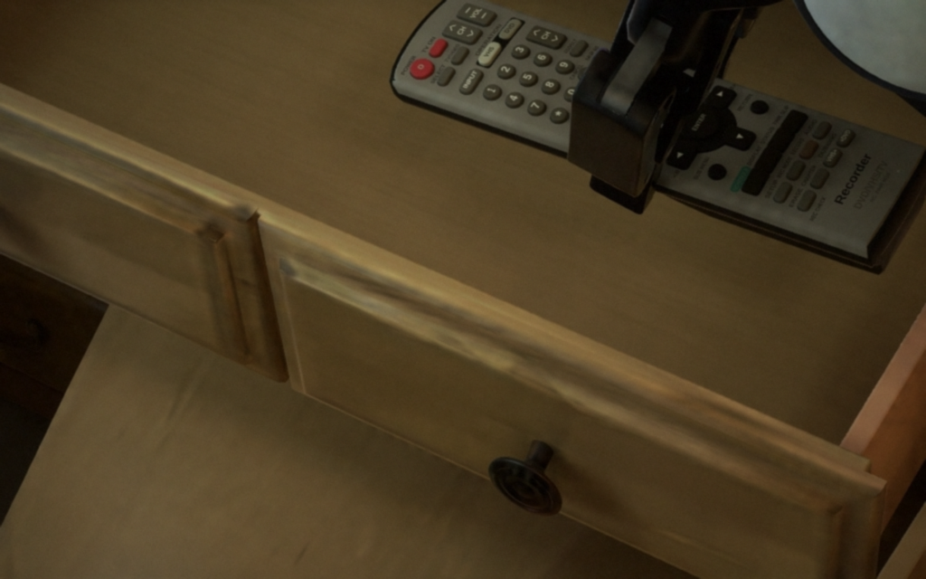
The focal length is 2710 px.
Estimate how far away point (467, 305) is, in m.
0.973
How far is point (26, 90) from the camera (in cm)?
118.4
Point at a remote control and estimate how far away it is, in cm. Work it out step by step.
Position in the image: (778, 175)
Opposite edges: (774, 239), (817, 110)
Size in pixels = √((817 − 774)² + (239 − 110)²) = 136 px
True size ≈ 4.9 cm
Distance = focal length × true size ÷ size in pixels = 2710 × 4.9 ÷ 136 = 97.6 cm
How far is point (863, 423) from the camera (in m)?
0.941
